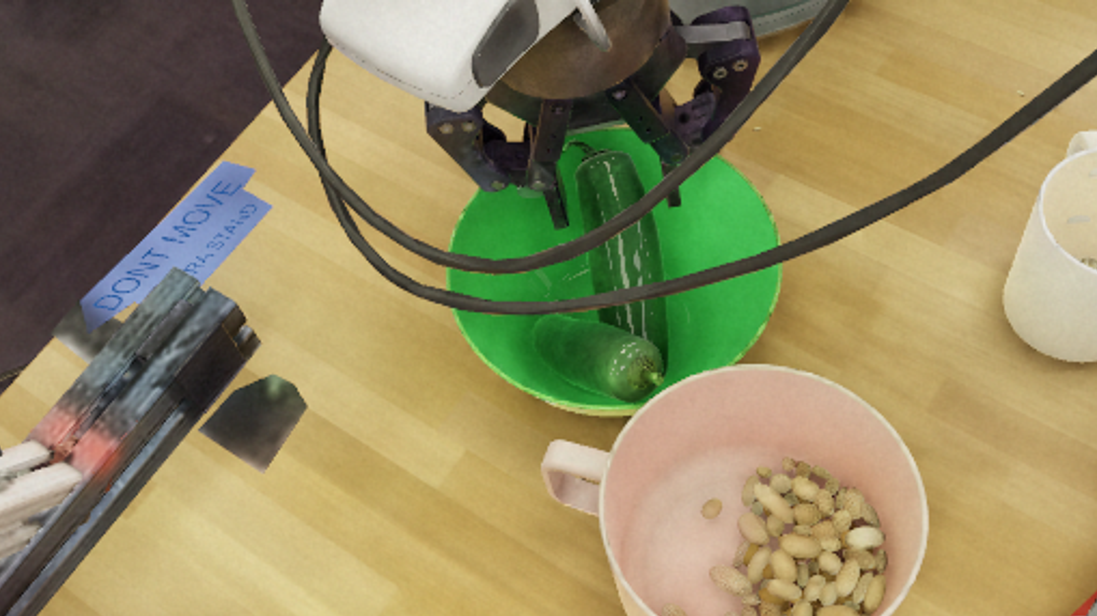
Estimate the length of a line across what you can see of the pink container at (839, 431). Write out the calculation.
Physical size: about 13.1 cm
Opposite edges: (622, 602), (894, 429)
Size in pixels = sqrt((894 - 622)^2 + (602 - 429)^2) = 322 px
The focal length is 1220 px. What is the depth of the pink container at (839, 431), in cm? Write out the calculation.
Depth = focal length * physical size / size in pixels = 1220 * 13.1 / 322 = 49.6 cm
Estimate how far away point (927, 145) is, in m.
0.65
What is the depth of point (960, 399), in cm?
58.5
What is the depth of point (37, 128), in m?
1.75
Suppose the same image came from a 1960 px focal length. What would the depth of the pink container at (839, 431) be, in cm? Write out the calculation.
Depth = focal length * physical size / size in pixels = 1960 * 13.1 / 322 = 79.7 cm
